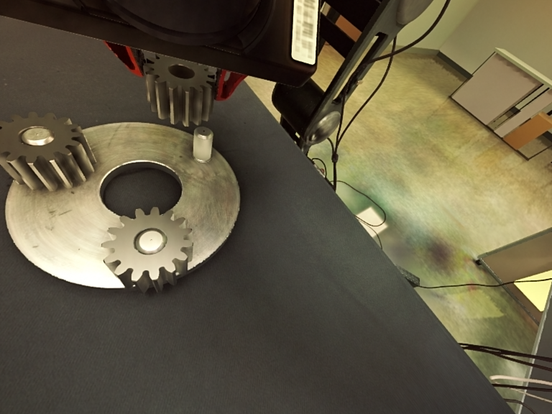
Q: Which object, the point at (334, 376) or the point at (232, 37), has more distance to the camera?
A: The point at (334, 376).
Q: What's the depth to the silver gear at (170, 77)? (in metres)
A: 0.135 metres.
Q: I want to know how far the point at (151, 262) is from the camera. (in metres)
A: 0.112 metres.
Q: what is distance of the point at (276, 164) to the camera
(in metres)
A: 0.227 metres.
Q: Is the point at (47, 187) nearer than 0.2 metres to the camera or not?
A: Yes.
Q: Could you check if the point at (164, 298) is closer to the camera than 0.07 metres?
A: No.
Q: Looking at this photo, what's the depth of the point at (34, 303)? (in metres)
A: 0.115 metres.
